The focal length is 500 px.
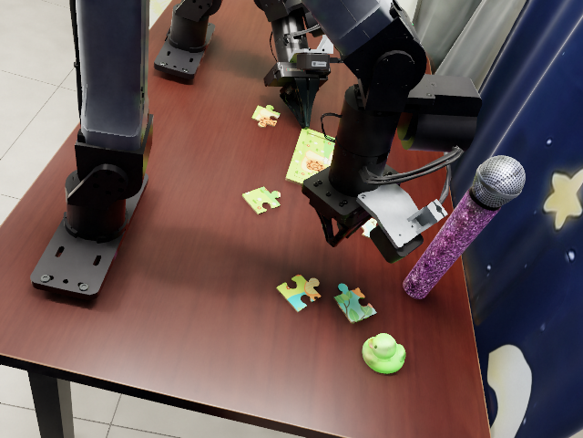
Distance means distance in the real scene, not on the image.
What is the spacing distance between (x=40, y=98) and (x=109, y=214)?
1576mm

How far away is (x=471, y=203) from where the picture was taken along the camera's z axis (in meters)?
0.55

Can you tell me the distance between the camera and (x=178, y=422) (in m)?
1.22

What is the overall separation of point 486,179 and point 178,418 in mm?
994

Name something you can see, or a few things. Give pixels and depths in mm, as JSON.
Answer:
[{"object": "purple glitter toy microphone", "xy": [445, 250], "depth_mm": 602}, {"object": "green rubber toy", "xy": [385, 357], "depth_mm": 566}]

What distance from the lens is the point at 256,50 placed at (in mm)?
1011

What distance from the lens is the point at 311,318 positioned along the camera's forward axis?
0.60 m

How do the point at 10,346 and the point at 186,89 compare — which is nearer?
the point at 10,346

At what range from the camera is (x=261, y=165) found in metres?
0.77

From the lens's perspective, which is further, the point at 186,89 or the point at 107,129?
the point at 186,89

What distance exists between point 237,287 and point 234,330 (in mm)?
59

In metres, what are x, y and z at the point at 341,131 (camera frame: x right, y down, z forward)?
(0.049, -0.086, 0.499)

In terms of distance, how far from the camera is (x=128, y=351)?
1.690ft

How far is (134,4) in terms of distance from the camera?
38.7 centimetres

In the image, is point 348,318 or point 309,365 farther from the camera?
point 348,318

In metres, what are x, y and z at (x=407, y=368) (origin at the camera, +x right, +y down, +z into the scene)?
(0.137, 0.176, 0.594)

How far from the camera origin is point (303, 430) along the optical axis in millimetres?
514

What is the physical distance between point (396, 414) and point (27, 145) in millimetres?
1586
